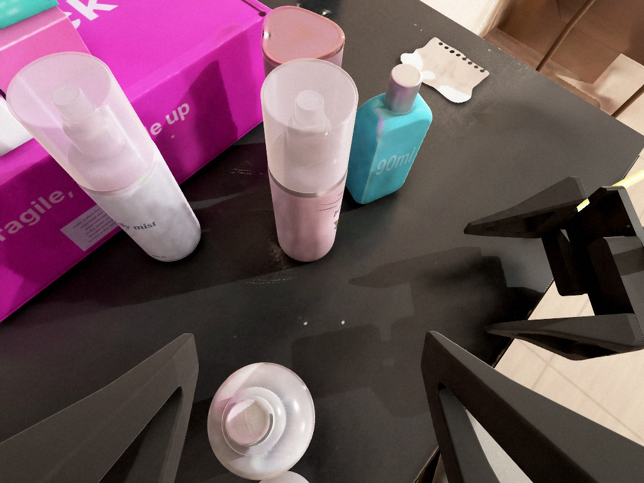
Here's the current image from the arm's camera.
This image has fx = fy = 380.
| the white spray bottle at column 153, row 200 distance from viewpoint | 25 centimetres |
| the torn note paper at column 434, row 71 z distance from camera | 44 centimetres |
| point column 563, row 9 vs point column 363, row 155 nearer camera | point column 363, row 155 |
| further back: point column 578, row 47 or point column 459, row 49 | point column 578, row 47 |
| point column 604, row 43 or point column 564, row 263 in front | point column 564, row 263 |
